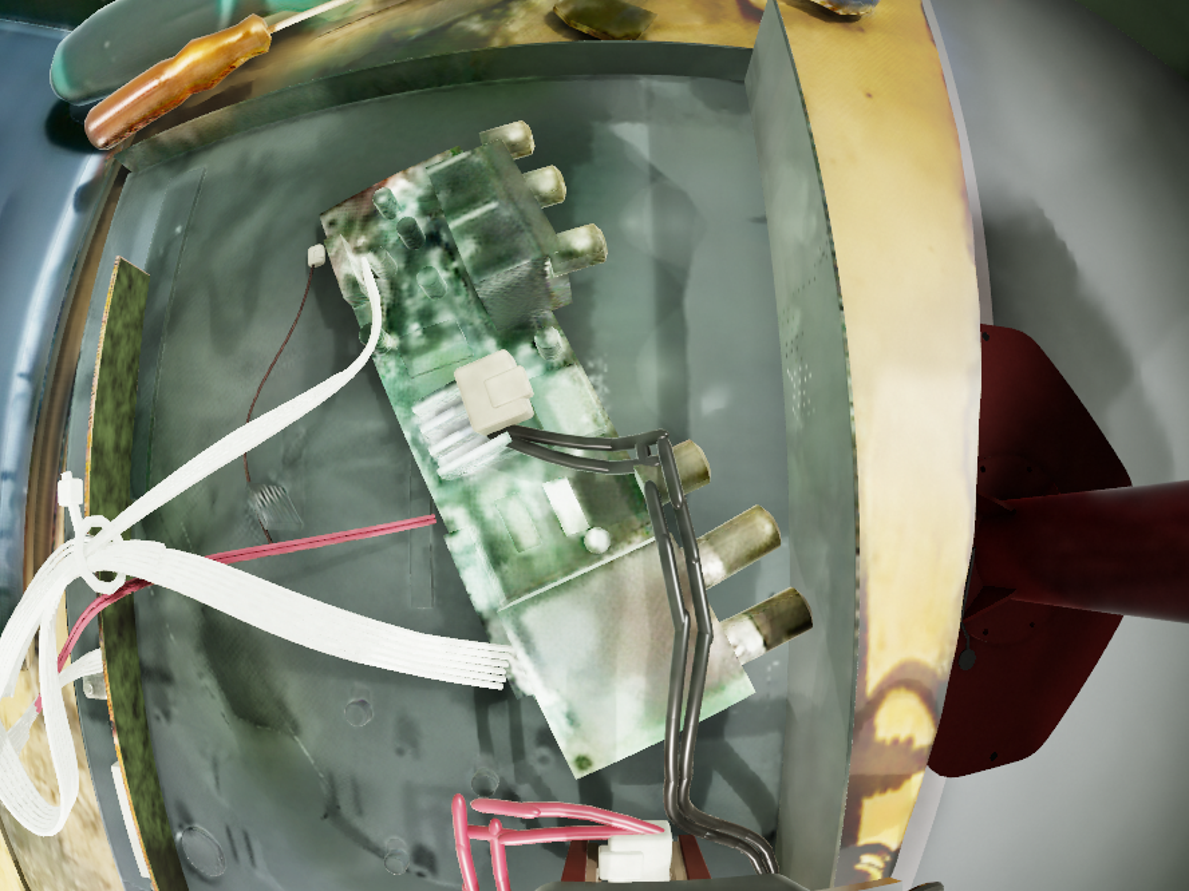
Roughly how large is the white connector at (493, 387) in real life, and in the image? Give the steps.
Real span ≈ 1.4 cm
Edge pixels: (482, 357), (508, 425)
Apparent span = √((508 − 482)² + (425 − 357)²) = 73 px
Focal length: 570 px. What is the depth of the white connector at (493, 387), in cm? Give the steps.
Distance from the camera = focal length × real span ÷ apparent span = 570 × 1.4 ÷ 73 = 10.9 cm
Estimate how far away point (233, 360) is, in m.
0.123
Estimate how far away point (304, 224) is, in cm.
12.5
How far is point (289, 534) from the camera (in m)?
0.121
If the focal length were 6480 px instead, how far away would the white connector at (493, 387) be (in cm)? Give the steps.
Distance from the camera = focal length × real span ÷ apparent span = 6480 × 1.4 ÷ 73 = 124.3 cm
